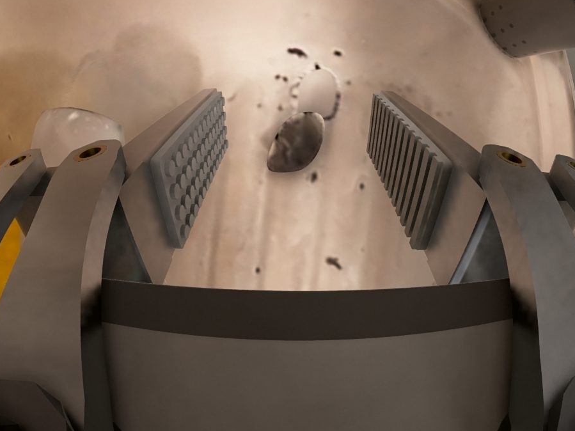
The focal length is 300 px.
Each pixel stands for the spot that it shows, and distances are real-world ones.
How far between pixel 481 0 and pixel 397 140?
0.424 feet

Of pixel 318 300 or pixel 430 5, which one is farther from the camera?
pixel 430 5

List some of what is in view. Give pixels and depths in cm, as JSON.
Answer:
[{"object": "small grey cup", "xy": [551, 18], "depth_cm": 7.5}]

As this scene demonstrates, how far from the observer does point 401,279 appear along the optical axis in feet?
0.488

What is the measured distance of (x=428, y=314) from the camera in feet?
0.076

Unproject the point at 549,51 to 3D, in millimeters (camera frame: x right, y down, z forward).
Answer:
(135, -83, 96)

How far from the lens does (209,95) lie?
8.6cm

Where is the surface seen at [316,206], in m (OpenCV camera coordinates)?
(0.015, -0.004, 0.153)

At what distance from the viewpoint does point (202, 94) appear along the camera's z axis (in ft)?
0.281

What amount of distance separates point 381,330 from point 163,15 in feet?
0.630

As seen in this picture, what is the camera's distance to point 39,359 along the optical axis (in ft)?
0.045

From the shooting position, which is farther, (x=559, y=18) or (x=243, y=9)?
(x=243, y=9)

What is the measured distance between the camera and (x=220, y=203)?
6.13 inches

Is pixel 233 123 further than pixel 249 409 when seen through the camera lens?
Yes

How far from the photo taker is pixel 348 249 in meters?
0.151

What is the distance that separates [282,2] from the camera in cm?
13.2

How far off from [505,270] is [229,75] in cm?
16.0

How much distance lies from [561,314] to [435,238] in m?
0.042
